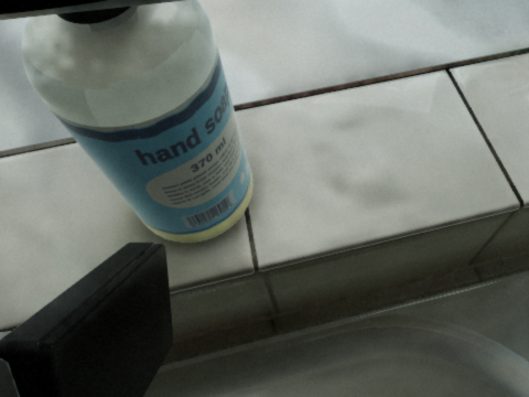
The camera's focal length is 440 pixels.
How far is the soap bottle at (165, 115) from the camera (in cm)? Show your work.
Actual size ≈ 6.0 cm
Edges: (75, 140), (231, 97)
Size in the image = √((231 - 75)² + (140 - 97)²) = 162 px
Depth = focal length × actual size / size in the image = 440 × 6.0 / 162 = 16.3 cm
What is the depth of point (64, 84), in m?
0.14
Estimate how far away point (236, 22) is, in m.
0.32
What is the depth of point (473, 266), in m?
0.33
